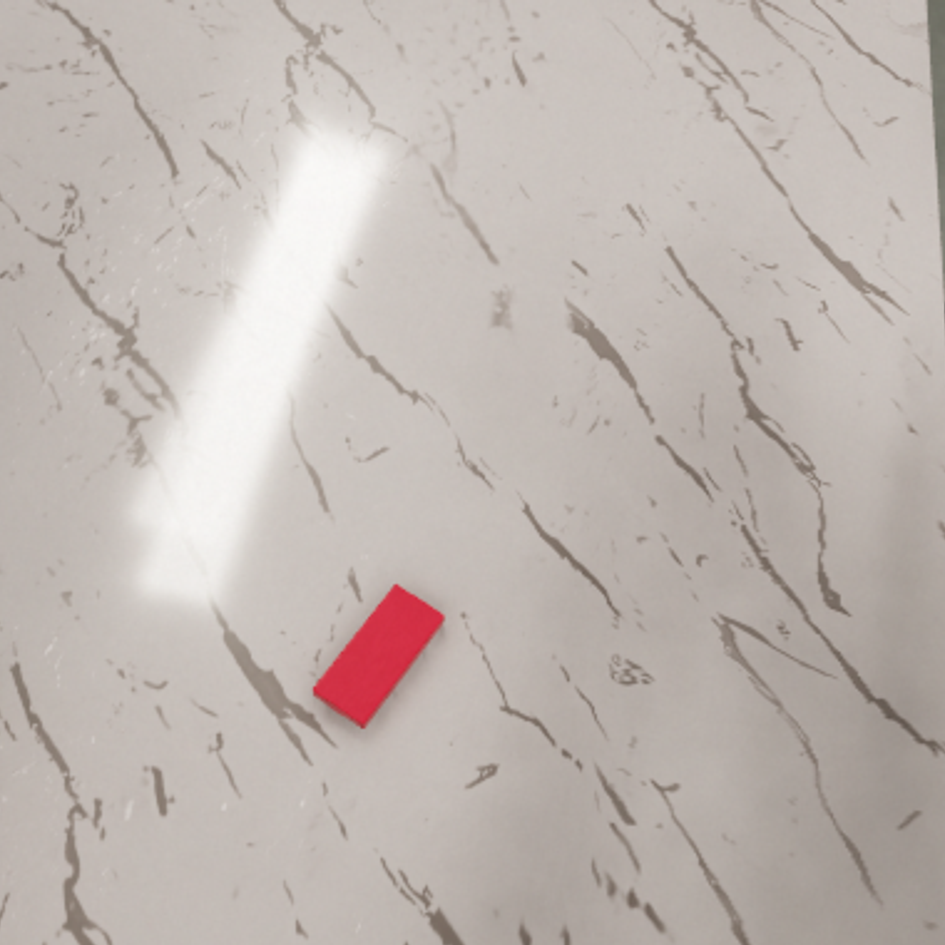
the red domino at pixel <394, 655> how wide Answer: 2.1 centimeters
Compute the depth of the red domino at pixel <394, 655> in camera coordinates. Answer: 38.2 centimeters
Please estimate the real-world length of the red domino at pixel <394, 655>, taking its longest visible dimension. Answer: 4.5 centimeters
